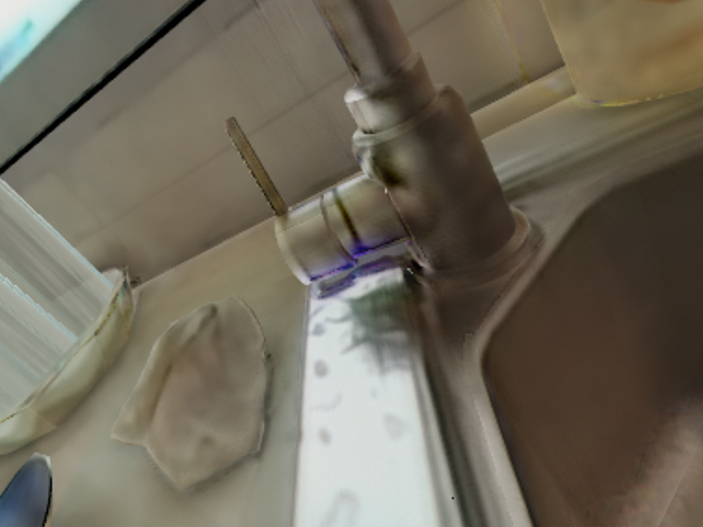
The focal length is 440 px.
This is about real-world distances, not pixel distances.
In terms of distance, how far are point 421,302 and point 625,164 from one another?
10.4 cm

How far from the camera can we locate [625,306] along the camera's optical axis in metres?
0.263

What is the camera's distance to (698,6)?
0.715ft

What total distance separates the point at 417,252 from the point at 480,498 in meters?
0.101

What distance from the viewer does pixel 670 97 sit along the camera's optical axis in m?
0.241

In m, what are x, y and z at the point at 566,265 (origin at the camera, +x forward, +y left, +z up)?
(0.226, -0.084, -0.001)

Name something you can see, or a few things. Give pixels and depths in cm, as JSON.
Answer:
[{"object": "steel tap", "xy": [449, 246], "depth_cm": 20.0}, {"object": "pale tray", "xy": [69, 386], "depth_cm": 26.2}]

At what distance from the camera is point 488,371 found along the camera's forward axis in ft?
0.611

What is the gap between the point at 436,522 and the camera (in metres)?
0.137

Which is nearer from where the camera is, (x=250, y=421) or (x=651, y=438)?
(x=250, y=421)

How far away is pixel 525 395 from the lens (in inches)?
8.44

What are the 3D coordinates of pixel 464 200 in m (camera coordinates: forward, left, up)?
(0.188, -0.036, 0.024)

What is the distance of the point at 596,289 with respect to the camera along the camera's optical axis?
9.64 inches

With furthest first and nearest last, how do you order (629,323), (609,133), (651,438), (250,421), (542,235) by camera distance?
1. (651,438)
2. (629,323)
3. (609,133)
4. (542,235)
5. (250,421)

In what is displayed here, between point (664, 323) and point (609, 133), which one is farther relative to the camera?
point (664, 323)

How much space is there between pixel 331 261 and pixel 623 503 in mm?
211

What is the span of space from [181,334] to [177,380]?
0.026m

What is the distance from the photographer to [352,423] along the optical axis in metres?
0.170
